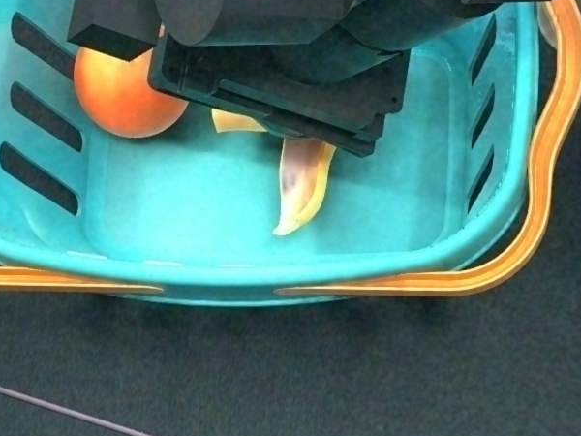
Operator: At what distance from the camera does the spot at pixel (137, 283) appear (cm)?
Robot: 70.9
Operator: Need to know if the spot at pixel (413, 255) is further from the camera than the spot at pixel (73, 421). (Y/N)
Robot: N
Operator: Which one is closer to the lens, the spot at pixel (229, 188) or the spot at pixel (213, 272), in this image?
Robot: spot at pixel (213, 272)
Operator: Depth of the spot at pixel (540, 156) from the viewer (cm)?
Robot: 70.4
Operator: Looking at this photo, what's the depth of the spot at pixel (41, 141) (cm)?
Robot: 80.9
